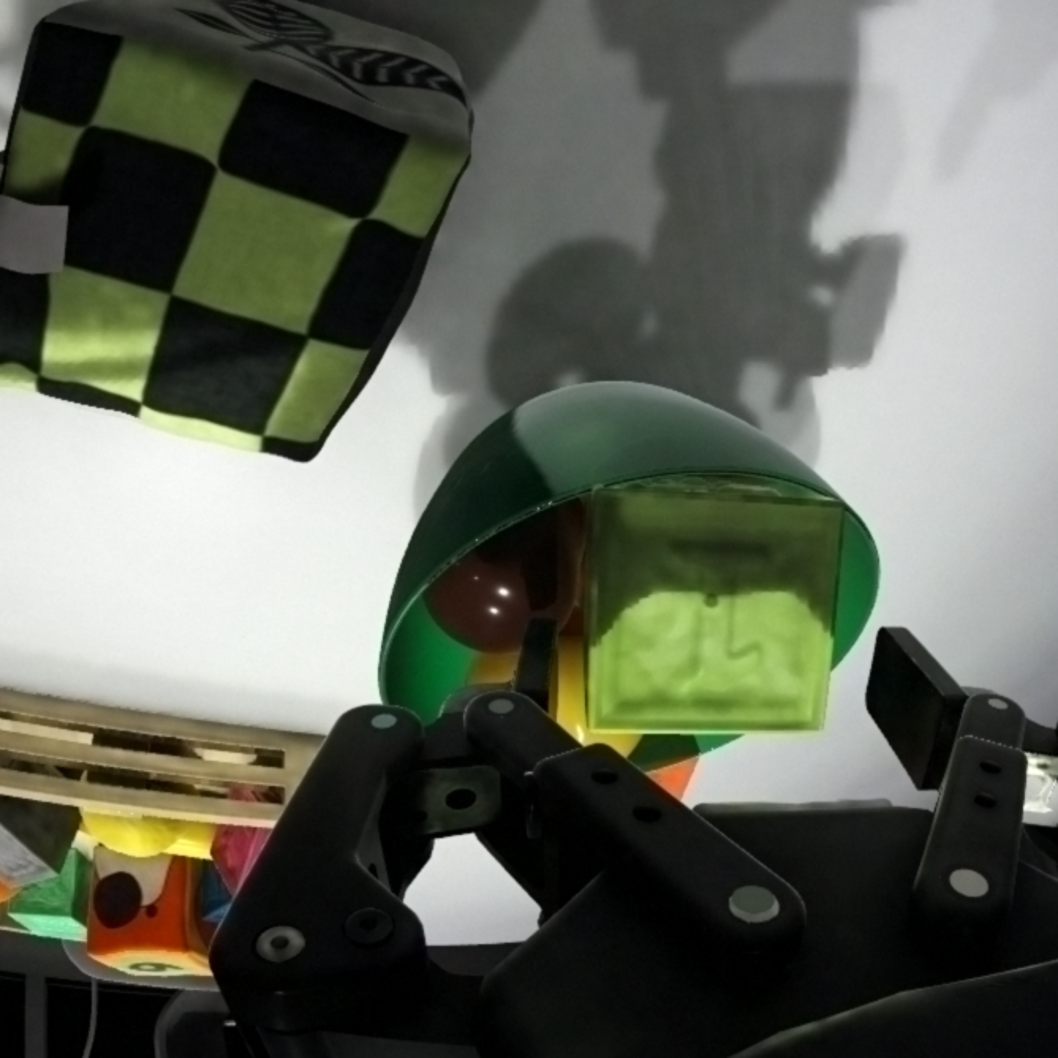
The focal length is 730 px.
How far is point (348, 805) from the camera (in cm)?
9.0
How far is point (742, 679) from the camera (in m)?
0.16
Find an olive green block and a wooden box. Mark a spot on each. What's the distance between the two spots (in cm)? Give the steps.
Olive green block: pixel (683, 585), depth: about 15.0 cm
Wooden box: pixel (212, 756), depth: about 34.6 cm
Gap in the image plane: about 23.7 cm
Depth gap = 34.6 - 15.0 = 19.6 cm
Total distance = sqrt(gap in the image plane^2 + depth gap^2) = sqrt(23.7^2 + 19.6^2) = 30.8 cm
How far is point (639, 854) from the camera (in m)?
0.08
